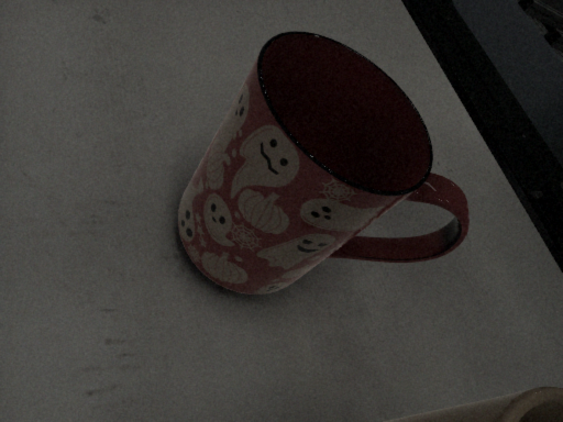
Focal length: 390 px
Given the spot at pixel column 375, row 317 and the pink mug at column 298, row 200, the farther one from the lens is the spot at pixel column 375, row 317.
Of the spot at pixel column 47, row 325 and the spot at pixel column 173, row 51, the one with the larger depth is the spot at pixel column 173, row 51.
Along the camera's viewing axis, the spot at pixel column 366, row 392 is two hundred thirty-eight millimetres out.
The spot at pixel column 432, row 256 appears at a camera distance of two hundred five millimetres.
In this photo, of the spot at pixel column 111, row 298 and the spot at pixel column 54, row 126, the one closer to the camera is the spot at pixel column 111, row 298.
